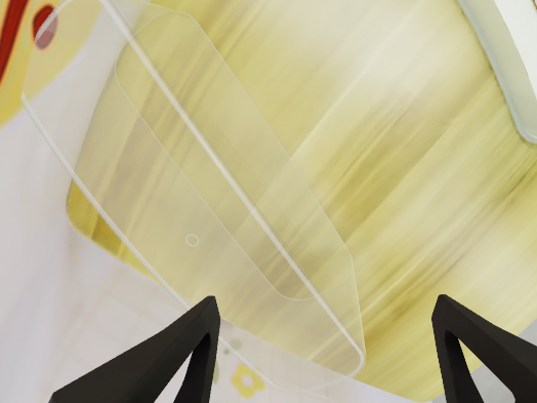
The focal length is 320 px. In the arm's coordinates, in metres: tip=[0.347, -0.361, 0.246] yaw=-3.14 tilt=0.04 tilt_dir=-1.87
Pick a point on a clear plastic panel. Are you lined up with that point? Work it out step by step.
Clear plastic panel: at (130, 153)
Going straight down, the gripper lands at: (315, 172)
Offset right in the image ≈ -0.096 m
Offset up in the image ≈ 0.055 m
Image right, in the arm's axes = (cos(yaw), sin(yaw)) = (cos(-3.14), sin(-3.14)) = (-1.000, -0.002)
Image up, in the arm's axes = (-sin(yaw), cos(yaw)) = (0.002, -1.000)
Move = offset right × image right + offset up × image up = -0.096 × (-1.000, -0.002) + 0.055 × (0.002, -1.000) = (0.096, -0.055) m
Goal = tip + move = (0.347, -0.361) + (0.096, -0.055) = (0.443, -0.416) m
Length of the move = √(0.096² + (-0.055)²) = 0.111 m
Lined up (within 0.02 m)? 0.111 ≥ 0.02, so no
